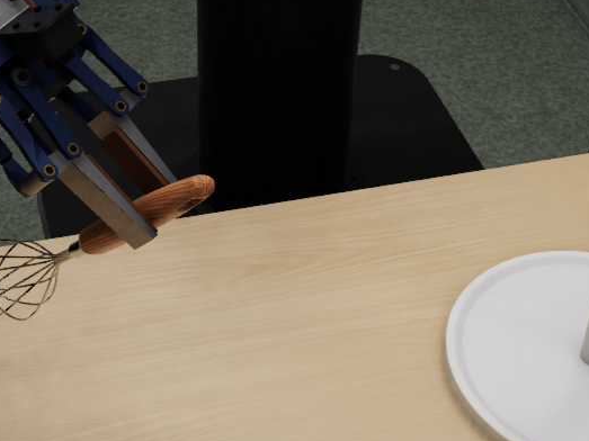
<question>How much is the distance from the spot at 250,308 to the whisk seen at 92,237?
A) 88.7 cm
B) 45.0 cm
C) 22.8 cm
D) 11.6 cm</question>
<answer>C</answer>
<question>The spot at 269,34 is how far from the camera?
A) 230.9 cm
B) 108.8 cm
C) 336.3 cm
D) 158.5 cm</question>
<answer>B</answer>
<question>Need to know if the whisk seen at 92,237 is further from the camera than the white stand seen at 567,395.
A) No
B) Yes</question>
<answer>A</answer>
<question>Is it the spot at 323,325 or the spot at 219,138 that's closer to the camera?
A) the spot at 219,138
B) the spot at 323,325</question>
<answer>B</answer>
<question>Tell me the distance between the camera and the spot at 585,354.
A) 83.5 cm
B) 155.7 cm</question>
<answer>A</answer>
<question>Please report the distance between the lens and the spot at 18,165.
A) 119.0 cm
B) 61.8 cm</question>
<answer>B</answer>
<question>How much further from the lens than the spot at 250,308 is the spot at 28,213?
A) 47.1 cm
B) 23.5 cm
C) 188.8 cm
D) 94.3 cm</question>
<answer>D</answer>
